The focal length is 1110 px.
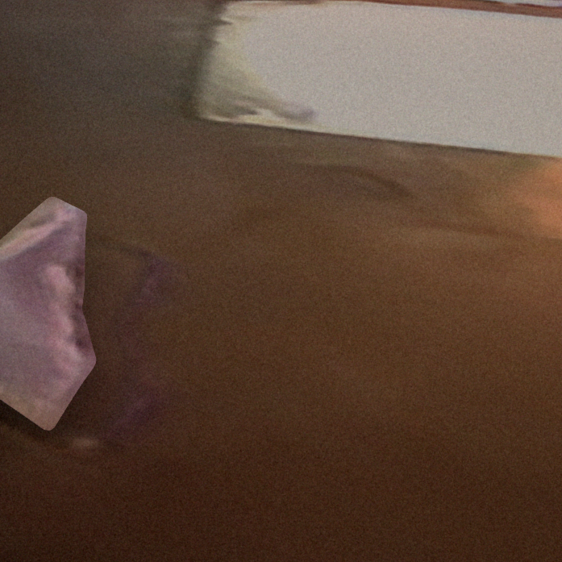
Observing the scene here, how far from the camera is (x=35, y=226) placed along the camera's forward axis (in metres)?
0.412

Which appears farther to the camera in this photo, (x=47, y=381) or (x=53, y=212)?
(x=53, y=212)

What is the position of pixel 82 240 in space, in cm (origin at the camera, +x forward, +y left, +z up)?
(40.1, 7.2, 1.5)

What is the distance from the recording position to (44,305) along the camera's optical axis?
37.9 cm

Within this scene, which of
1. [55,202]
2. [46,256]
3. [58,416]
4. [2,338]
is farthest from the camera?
[55,202]

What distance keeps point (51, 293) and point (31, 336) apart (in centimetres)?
2.3

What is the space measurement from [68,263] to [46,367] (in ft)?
0.172

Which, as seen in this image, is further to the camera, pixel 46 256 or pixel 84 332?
pixel 46 256

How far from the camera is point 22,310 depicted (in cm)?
37.5

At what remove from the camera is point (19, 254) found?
0.398m

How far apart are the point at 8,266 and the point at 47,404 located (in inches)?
2.77

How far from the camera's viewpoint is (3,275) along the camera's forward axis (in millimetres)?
387

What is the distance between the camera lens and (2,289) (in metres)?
0.380

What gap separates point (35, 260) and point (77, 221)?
0.023m

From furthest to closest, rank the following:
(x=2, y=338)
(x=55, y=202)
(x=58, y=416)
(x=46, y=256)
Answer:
1. (x=55, y=202)
2. (x=46, y=256)
3. (x=2, y=338)
4. (x=58, y=416)

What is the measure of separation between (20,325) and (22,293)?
1.5 cm

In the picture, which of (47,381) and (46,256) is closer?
(47,381)

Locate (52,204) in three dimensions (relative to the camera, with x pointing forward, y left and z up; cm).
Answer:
(42.2, 8.8, 2.9)

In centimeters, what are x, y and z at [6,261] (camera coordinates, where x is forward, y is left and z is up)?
(39.4, 9.8, 0.7)

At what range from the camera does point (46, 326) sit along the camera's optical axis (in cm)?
37.1

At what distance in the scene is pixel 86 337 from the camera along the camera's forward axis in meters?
0.366

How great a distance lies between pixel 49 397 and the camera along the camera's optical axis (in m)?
0.344

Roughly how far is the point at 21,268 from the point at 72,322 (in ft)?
0.110
